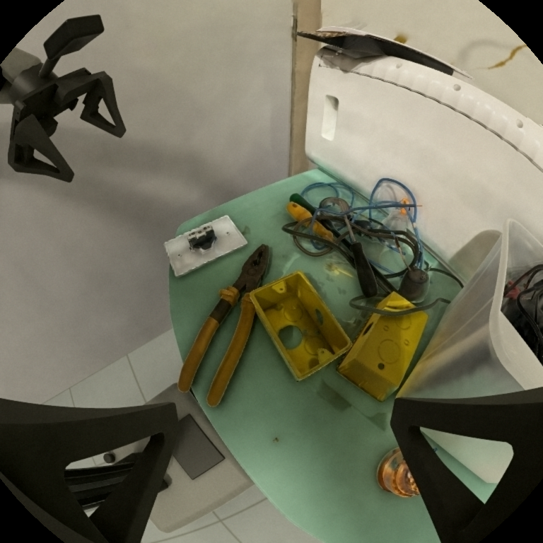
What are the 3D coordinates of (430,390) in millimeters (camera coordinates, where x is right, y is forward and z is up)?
(137, 152, -103)

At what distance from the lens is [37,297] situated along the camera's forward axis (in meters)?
0.48

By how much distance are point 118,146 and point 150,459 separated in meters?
0.61

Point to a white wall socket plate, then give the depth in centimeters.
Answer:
[218,236], 36.2 centimeters

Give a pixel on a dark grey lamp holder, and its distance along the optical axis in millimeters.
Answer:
[416, 288], 268 millimeters

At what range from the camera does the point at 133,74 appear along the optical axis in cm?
32.3

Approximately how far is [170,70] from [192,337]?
0.57 metres

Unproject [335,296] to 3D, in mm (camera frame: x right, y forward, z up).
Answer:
(84, 300, -33)

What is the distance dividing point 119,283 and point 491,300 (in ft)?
2.98

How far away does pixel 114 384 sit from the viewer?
0.88m

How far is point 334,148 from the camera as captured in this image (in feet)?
1.25

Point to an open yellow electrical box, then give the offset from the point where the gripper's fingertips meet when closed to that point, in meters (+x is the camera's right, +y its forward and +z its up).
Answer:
[283, 303], offset (0.008, 0.214, 0.019)

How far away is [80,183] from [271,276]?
1.736 ft

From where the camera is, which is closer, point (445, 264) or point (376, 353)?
point (376, 353)

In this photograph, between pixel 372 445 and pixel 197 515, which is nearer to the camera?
pixel 372 445

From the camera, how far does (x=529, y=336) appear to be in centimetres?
12.1

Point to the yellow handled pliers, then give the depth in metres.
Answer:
[192,361], 0.233 metres

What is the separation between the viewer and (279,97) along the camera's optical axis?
0.58 metres

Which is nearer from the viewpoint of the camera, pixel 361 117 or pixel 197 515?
pixel 361 117

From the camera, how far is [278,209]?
0.40 metres

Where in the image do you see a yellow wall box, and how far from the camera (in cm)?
(399, 334), 21.9 cm

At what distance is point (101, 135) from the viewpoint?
37.8 centimetres
